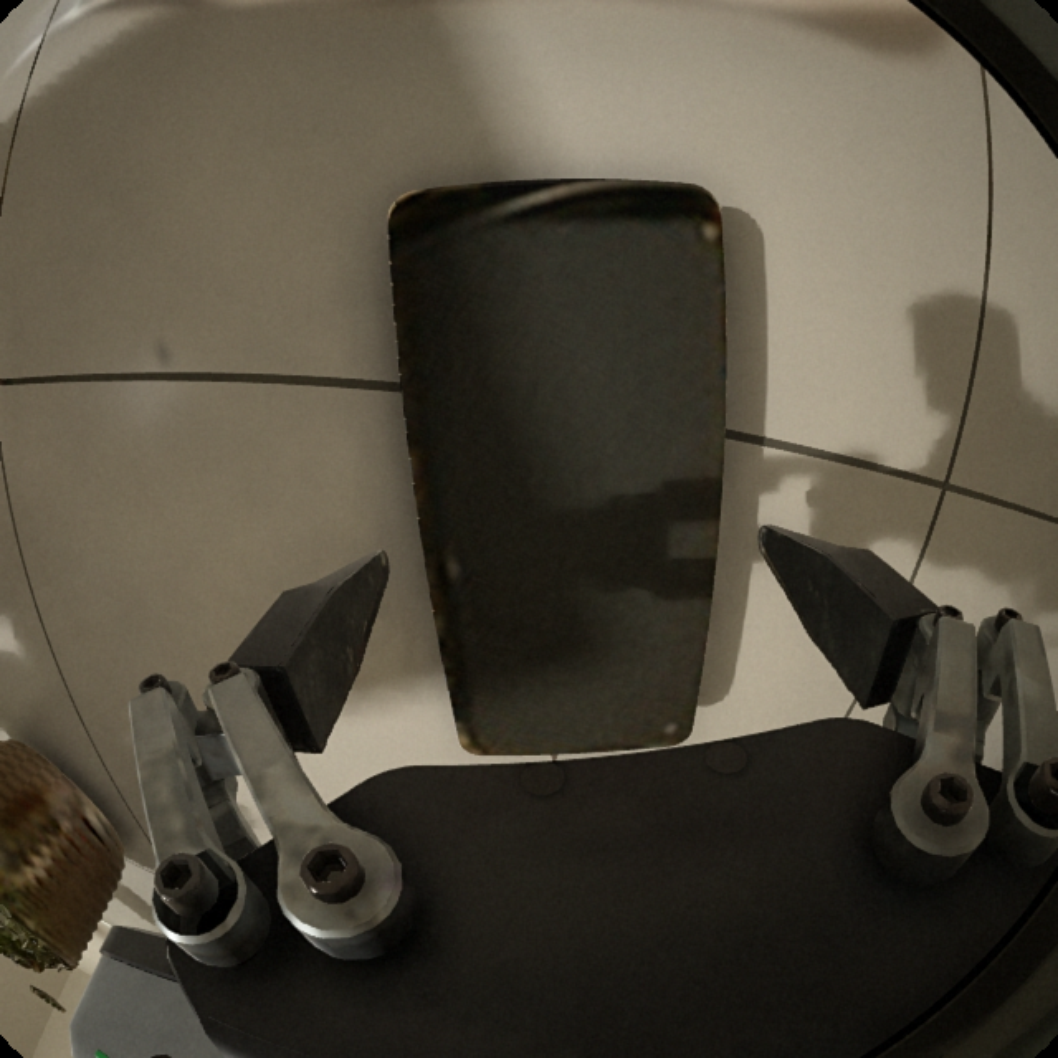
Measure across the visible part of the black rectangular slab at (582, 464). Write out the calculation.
Real span ≈ 8.5 cm
Endpoints: (411, 474), (723, 457)
Span in pixels = √((723 − 411)² + (474 − 457)²) = 312 px
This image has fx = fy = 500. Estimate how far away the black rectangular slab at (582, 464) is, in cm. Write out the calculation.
Depth = focal length × real span ÷ span in pixels = 500 × 8.5 ÷ 312 = 13.6 cm
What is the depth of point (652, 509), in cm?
13.6
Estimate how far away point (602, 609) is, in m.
0.148
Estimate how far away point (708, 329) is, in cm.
11.7
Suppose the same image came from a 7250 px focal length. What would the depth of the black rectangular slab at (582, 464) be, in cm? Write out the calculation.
Depth = focal length × real span ÷ span in pixels = 7250 × 8.5 ÷ 312 = 197.5 cm
